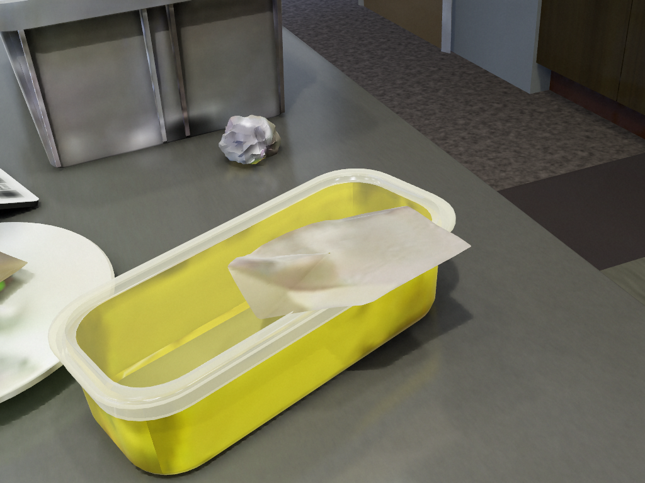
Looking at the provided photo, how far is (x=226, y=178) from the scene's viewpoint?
2.161 ft

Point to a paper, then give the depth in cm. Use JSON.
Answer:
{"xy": [398, 256], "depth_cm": 40.3}

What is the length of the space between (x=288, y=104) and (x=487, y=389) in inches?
18.32

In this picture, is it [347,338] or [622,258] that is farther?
[622,258]

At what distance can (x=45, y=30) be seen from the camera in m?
0.625

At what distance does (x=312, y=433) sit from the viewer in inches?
15.62

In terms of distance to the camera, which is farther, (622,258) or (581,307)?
(622,258)

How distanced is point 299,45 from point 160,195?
1.350 ft

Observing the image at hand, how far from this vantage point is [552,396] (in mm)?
408

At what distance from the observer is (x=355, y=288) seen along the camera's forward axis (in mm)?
388

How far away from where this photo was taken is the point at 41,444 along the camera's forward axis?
40.2cm

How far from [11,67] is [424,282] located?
29.39 inches

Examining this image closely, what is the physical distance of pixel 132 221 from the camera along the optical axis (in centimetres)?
60.4

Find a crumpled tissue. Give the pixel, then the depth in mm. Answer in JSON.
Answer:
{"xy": [259, 138], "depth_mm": 665}

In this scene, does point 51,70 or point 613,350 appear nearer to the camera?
point 613,350

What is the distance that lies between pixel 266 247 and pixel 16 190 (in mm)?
317

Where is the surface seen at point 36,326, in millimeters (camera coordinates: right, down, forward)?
(-188, 56, 485)

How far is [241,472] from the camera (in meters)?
0.377

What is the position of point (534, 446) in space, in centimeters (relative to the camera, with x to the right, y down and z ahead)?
(10.9, 10.6, 37.9)
